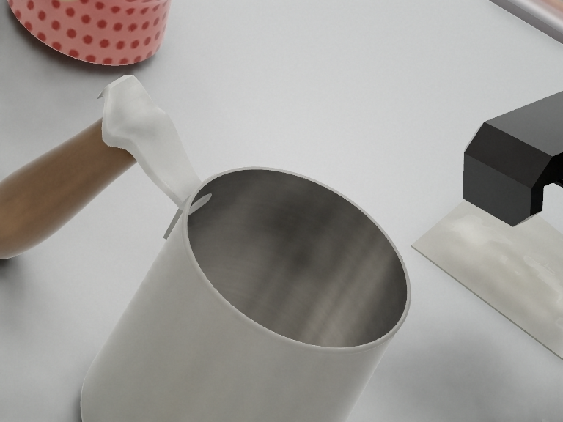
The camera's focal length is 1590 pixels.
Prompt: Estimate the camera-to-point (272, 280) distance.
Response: Estimated at 52.0 centimetres.

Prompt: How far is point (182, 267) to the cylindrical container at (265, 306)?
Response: They're about 8.5 centimetres apart.

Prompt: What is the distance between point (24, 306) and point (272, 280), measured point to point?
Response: Close to 8.3 centimetres.

